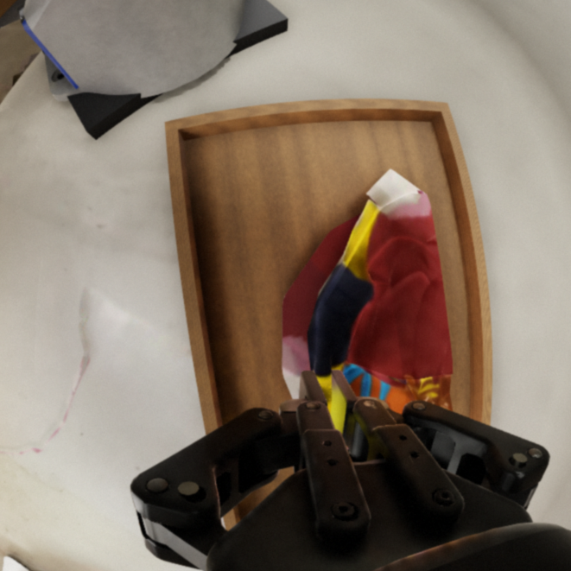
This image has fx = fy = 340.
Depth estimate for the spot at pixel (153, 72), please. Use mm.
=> Around 184 mm.
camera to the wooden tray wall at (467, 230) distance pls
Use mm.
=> About 202 mm.
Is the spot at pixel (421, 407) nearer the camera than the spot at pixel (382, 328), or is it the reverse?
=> The spot at pixel (421, 407) is nearer.
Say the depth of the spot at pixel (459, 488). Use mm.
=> About 73 mm.
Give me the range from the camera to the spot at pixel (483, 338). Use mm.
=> I'd say 196 mm.
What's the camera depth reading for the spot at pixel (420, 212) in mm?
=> Roughly 194 mm.
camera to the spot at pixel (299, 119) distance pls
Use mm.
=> It's 205 mm away.
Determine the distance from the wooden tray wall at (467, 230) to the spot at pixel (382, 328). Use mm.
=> Just about 96 mm.
